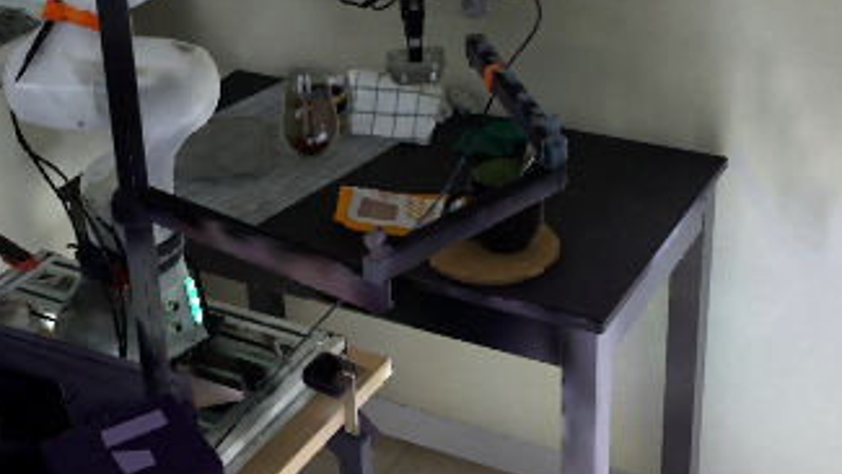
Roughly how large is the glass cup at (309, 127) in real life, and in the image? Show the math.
Real span: about 13.4 cm
Edge pixels: (309, 75), (309, 159)
Span in the image = 159 - 75 = 84 px
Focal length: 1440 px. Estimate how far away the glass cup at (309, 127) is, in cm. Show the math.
Distance from the camera = focal length * real span / span in the image = 1440 * 13.4 / 84 = 229.7 cm
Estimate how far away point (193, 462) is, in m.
1.353
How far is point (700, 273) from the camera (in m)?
2.217
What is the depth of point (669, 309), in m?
2.279
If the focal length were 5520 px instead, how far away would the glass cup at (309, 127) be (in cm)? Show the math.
Distance from the camera = focal length * real span / span in the image = 5520 * 13.4 / 84 = 880.6 cm
